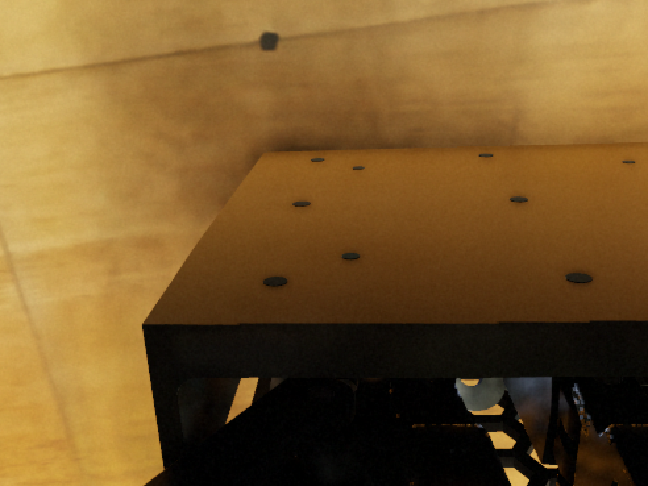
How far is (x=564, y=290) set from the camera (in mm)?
109

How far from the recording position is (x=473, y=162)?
201 millimetres

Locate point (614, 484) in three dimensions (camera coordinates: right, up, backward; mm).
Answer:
(42, -35, -100)

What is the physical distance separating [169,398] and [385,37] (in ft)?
0.479

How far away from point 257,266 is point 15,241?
15.2 cm

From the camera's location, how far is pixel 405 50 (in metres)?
0.219

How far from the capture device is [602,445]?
10.6 cm

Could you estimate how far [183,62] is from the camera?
22.4 centimetres

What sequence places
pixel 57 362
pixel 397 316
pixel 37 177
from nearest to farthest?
pixel 397 316 → pixel 37 177 → pixel 57 362

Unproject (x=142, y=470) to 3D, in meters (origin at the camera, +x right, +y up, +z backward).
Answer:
(-0.069, -0.088, -0.272)

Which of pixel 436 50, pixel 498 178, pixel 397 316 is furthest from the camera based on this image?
pixel 436 50

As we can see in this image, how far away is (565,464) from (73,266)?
180 mm

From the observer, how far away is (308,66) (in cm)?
22.2

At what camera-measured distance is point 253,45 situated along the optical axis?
22.1 centimetres

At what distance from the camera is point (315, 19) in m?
0.218

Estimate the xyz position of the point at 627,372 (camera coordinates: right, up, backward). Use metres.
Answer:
(0.044, -0.018, -0.100)

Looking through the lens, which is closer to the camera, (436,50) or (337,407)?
(337,407)

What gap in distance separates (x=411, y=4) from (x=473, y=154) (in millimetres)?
48

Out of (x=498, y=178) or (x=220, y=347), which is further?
(x=498, y=178)

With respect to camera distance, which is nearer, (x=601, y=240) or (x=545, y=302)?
(x=545, y=302)

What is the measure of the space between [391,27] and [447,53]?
19 millimetres

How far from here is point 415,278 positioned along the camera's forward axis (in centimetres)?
11.6

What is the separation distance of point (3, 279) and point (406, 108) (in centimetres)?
15.0
